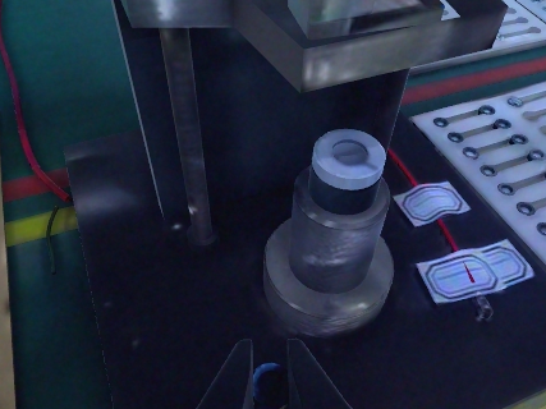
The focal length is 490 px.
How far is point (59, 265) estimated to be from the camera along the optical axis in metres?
0.257

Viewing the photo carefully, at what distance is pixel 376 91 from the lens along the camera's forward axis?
248 millimetres

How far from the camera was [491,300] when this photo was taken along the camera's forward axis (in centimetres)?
23.1

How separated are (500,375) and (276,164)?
5.57 inches

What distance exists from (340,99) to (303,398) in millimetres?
184

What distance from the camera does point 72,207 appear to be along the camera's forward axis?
282 millimetres

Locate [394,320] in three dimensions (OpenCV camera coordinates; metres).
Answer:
(0.055, 0.052, 0.223)

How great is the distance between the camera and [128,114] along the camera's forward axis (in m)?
0.337

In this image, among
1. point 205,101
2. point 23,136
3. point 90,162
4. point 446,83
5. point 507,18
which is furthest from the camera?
point 507,18

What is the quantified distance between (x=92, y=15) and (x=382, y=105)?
306 millimetres

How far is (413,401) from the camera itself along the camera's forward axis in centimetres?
20.0

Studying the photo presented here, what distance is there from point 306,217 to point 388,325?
7.6cm

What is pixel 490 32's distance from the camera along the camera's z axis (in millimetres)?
134

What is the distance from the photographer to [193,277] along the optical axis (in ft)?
0.770

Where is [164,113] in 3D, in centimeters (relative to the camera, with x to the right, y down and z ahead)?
(-4.6, -3.9, 20.7)

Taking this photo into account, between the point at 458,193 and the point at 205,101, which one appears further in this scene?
the point at 458,193

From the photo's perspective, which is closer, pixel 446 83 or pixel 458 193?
pixel 458 193
